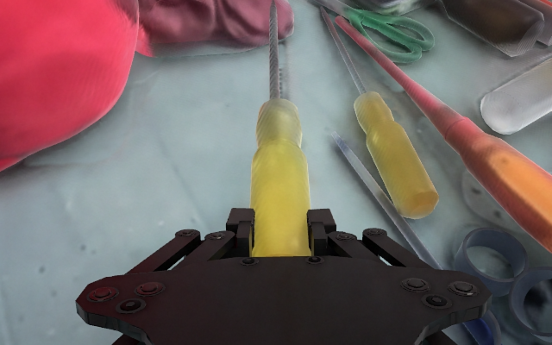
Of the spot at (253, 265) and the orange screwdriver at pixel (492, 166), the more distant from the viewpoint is the orange screwdriver at pixel (492, 166).
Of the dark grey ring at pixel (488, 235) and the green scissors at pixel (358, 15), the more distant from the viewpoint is the green scissors.
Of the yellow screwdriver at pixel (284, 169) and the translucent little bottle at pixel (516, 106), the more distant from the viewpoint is the translucent little bottle.
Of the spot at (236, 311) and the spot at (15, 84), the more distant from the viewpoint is the spot at (15, 84).
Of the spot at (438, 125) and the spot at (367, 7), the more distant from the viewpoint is the spot at (367, 7).
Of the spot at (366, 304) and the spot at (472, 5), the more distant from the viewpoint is the spot at (472, 5).
